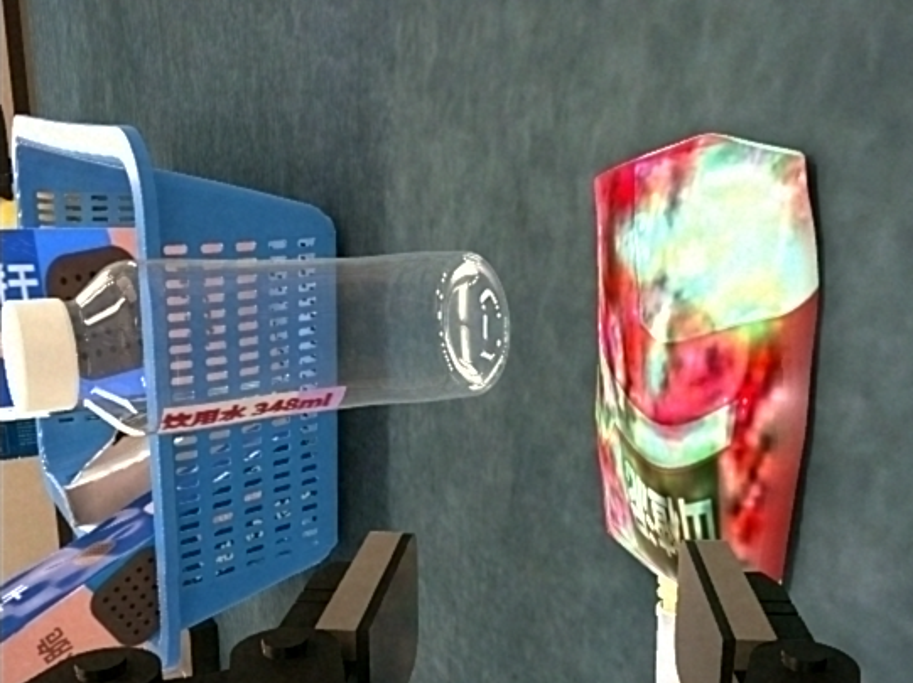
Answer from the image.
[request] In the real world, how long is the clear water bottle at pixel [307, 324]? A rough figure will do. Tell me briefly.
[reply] close to 15 cm
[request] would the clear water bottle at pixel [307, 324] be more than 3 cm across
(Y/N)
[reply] Y
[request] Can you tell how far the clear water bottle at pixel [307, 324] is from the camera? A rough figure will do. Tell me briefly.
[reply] Looks like 34 cm.
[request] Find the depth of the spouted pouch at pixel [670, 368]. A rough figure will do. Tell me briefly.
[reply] 28 cm.
